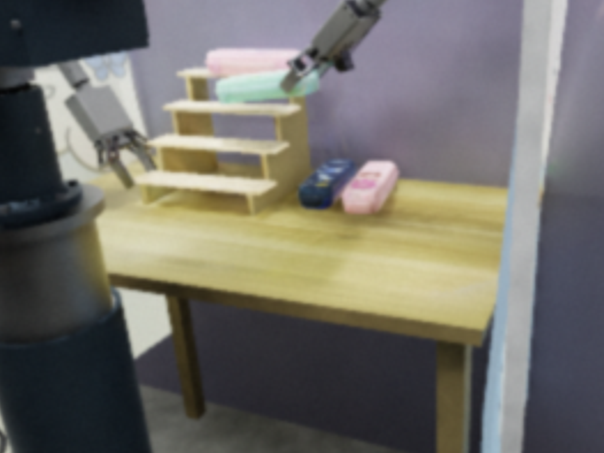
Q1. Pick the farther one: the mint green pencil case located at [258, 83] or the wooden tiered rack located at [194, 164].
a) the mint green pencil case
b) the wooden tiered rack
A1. b) the wooden tiered rack

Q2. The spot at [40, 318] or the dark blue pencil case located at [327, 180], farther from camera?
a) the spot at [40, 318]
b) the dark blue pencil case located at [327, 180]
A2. b) the dark blue pencil case located at [327, 180]

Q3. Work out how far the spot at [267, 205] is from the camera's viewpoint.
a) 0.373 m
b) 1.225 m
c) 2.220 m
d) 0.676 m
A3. b) 1.225 m

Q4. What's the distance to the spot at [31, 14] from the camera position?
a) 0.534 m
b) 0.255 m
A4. a) 0.534 m

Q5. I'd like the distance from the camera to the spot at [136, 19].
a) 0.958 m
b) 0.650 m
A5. b) 0.650 m

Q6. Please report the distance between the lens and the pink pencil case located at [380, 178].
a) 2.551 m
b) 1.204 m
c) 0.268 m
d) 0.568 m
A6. b) 1.204 m

